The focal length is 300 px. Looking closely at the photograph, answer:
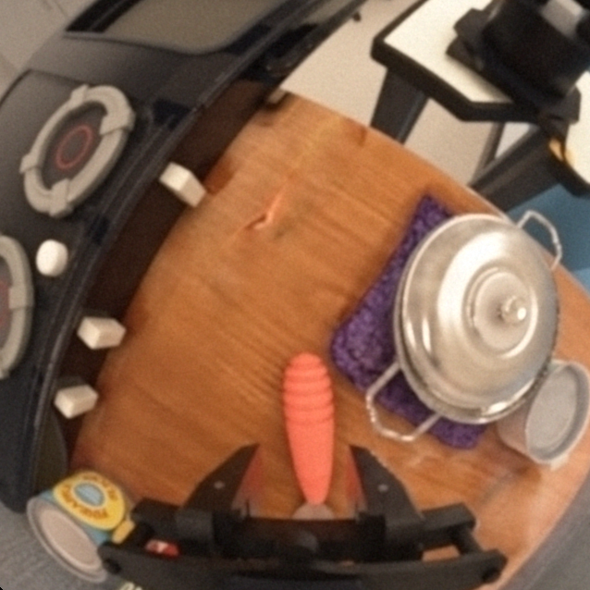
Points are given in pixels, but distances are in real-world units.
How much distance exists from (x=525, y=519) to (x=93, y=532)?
309 mm

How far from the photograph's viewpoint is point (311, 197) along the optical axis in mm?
164

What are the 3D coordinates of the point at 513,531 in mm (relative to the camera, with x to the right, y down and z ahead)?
(172, 195, 140)

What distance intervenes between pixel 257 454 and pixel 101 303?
111 millimetres

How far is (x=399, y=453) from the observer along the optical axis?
0.497 feet

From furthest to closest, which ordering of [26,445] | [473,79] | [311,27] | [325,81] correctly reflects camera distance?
[325,81] → [473,79] → [311,27] → [26,445]

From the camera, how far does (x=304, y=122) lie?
0.550ft

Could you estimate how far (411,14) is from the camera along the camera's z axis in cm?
18.9

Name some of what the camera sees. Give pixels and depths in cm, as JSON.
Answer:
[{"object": "silver lid", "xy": [451, 333], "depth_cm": 11.3}, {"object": "black toy stove", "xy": [215, 23], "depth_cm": 16.9}, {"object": "silver pot", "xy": [420, 387], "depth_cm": 12.2}, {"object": "fork", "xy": [313, 432], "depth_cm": 13.5}]

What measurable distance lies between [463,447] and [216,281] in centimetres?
17.5

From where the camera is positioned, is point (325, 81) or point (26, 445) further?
point (325, 81)

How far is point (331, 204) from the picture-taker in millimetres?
163

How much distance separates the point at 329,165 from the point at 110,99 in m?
0.14

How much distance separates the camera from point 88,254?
0.395 ft

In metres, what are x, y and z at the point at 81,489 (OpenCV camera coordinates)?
(-0.142, 0.127, 0.131)

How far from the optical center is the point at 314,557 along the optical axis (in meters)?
0.04

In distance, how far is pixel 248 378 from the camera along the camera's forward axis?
15.9 centimetres

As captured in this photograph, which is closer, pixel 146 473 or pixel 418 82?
pixel 146 473
